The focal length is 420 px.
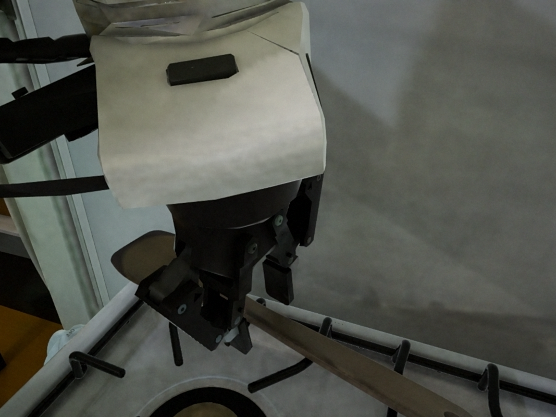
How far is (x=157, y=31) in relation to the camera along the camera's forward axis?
13.0 cm

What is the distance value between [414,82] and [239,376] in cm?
26.4

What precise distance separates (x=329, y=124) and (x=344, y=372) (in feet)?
0.61

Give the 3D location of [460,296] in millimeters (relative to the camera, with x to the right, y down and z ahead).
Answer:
(160, 78, 375)

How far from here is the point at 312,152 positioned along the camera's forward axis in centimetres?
11.6

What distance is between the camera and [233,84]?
0.394ft

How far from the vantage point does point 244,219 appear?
19.1cm

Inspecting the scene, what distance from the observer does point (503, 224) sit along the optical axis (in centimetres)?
33.0

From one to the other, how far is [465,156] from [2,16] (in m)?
0.43

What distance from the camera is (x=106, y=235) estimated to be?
1.648 feet

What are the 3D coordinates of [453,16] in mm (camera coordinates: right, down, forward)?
(112, -123, 272)

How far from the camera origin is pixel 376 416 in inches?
12.42

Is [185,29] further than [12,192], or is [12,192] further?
[12,192]

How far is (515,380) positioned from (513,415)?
2.4 centimetres

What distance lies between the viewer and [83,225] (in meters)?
0.51

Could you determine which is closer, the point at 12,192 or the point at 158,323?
the point at 12,192

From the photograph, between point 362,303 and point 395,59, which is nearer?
point 395,59

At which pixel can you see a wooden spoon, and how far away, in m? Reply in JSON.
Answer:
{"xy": [323, 355], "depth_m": 0.286}
